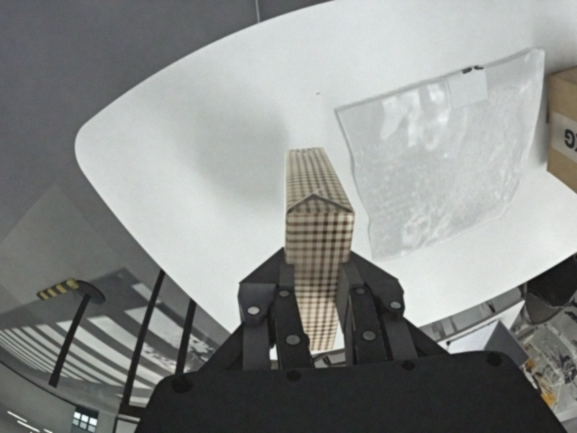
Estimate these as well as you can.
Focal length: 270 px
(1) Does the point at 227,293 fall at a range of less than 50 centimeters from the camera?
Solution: yes
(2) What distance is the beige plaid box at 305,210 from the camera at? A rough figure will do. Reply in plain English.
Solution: The beige plaid box at 305,210 is at a depth of 11 centimeters.
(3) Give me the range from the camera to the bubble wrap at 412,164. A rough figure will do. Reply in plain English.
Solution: As far as I can tell, the bubble wrap at 412,164 is 25 centimeters from the camera.
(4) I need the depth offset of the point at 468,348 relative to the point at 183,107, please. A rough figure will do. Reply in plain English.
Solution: The offset in depth of the point at 468,348 relative to the point at 183,107 is 73 centimeters.
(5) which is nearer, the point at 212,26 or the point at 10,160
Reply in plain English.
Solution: For the point at 212,26 versus the point at 10,160, closer to the camera is the point at 212,26.
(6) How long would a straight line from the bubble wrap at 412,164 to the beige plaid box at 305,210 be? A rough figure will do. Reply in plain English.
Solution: Between the bubble wrap at 412,164 and the beige plaid box at 305,210, the distance is 19 centimeters.
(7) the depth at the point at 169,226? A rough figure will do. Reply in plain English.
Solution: The depth of the point at 169,226 is 30 centimeters.
